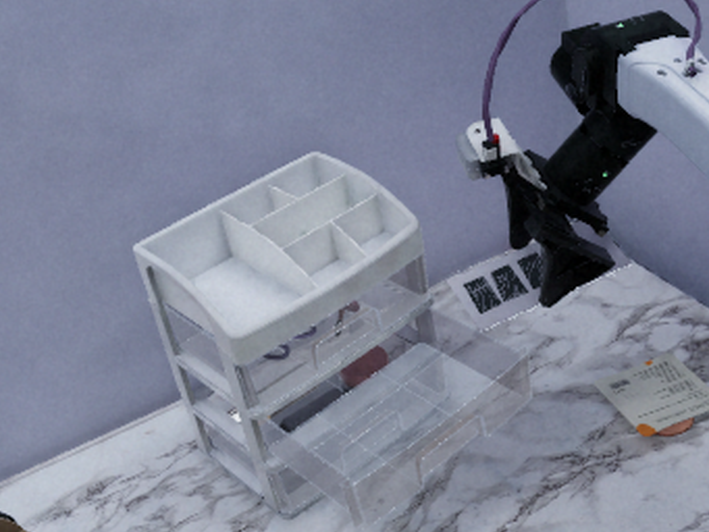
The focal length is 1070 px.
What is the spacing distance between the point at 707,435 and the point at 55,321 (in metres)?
0.694

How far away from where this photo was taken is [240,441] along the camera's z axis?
43.10 inches

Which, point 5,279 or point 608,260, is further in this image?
point 5,279

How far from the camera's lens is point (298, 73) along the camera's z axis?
1185mm

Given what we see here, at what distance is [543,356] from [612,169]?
34.9 centimetres

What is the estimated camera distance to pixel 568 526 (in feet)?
3.332

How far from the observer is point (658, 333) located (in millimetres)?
1224

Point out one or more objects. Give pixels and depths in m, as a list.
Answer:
- white makeup organizer (350, 339): 1.076 m
- pale yellow packet (649, 391): 1.138 m

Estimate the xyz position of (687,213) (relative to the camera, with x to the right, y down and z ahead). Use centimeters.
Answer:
(40.4, -6.4, 127.9)

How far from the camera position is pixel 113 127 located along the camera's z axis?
44.00 inches

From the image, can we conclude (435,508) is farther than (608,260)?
Yes

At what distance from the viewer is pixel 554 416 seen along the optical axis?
114.3 centimetres

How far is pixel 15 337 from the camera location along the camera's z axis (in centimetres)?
116.8

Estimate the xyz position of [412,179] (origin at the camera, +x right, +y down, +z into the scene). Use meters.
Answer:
(0.072, -0.107, 1.313)

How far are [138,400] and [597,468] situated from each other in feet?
1.745

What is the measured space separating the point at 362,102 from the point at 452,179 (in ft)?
0.570

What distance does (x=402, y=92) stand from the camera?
1.256m
